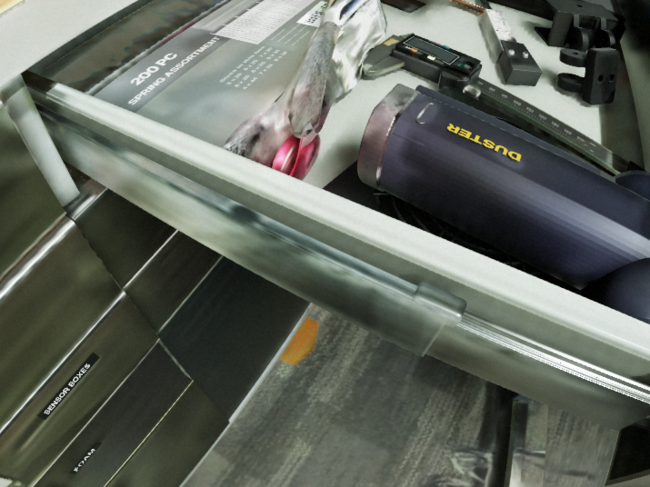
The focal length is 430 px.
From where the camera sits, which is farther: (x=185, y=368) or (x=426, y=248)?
(x=185, y=368)

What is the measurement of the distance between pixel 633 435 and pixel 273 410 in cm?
84.1

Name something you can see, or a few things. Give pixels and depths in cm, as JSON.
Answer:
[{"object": "dark cylinder", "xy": [641, 233], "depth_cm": 13.6}, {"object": "drawer", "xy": [79, 374], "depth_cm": 27.6}, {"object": "plastic bag", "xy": [334, 54], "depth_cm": 22.8}, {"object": "digital calipers", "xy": [392, 57], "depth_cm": 27.8}]

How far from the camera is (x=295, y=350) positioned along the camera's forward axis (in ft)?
3.217

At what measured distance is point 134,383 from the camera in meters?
0.363

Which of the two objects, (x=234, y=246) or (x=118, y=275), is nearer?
(x=234, y=246)

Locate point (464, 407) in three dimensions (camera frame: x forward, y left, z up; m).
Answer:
(0.905, -0.324, -0.381)

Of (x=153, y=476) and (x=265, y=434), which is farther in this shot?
(x=265, y=434)

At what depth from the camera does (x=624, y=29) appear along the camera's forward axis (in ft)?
1.017

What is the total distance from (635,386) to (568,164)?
0.300 feet

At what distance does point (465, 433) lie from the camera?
0.870 metres

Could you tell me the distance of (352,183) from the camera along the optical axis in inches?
8.33

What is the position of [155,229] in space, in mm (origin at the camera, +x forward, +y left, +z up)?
(300, 125, 8)

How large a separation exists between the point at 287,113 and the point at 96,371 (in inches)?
9.82

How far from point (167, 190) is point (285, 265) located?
0.059 meters

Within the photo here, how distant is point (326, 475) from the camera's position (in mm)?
818

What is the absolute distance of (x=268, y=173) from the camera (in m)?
0.151

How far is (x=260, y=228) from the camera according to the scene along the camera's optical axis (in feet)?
0.501
